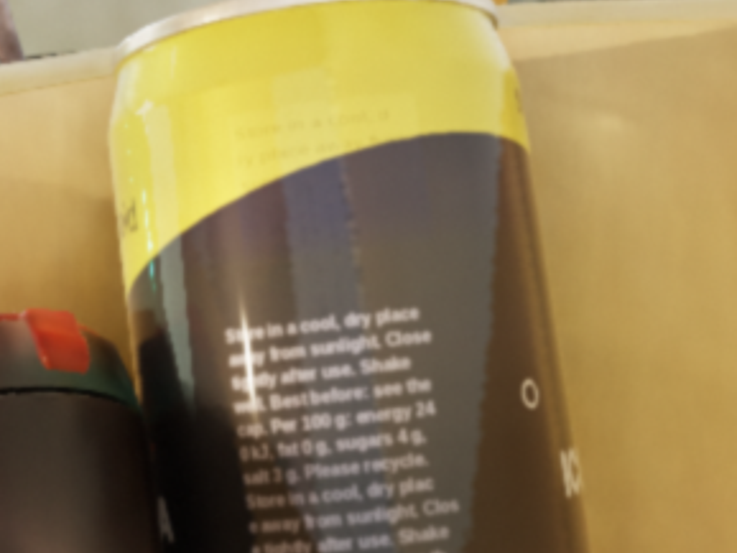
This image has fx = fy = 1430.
[request] Looking at this photo, what's the depth of the spot at x=516, y=373 in centimetres? Answer in a sentence.
[reply] The image puts the spot at x=516, y=373 at a depth of 17.6 cm.
[request] Is it the case that the spot at x=626, y=495 lies farther from the camera than the spot at x=452, y=518?
[reply] yes
[request] What's the depth of the spot at x=707, y=365 in this frame in centimetres? Answer in a sentence.
[reply] The estimated depth of the spot at x=707, y=365 from the camera is 22.9 cm.
[request] What depth does the camera see the spot at x=580, y=307 at in centimetres? Answer in a sentence.
[reply] Measured from the camera, the spot at x=580, y=307 is 23.2 cm away.
